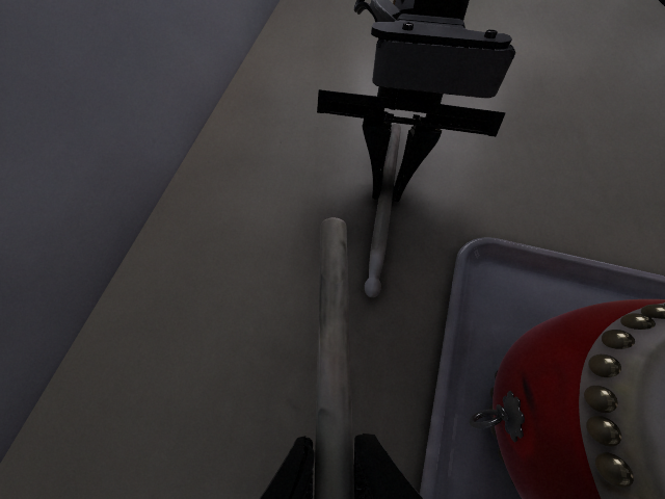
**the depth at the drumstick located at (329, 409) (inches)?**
About 4 in.

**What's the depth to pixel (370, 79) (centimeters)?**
Close to 40 cm.

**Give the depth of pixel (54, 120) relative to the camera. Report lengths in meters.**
I'd estimate 0.21 m.

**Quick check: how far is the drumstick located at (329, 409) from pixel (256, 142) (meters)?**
About 0.34 m.

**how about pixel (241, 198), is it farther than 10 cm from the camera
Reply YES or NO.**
YES

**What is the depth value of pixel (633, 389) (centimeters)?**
Pixel (633, 389) sits about 9 cm away.

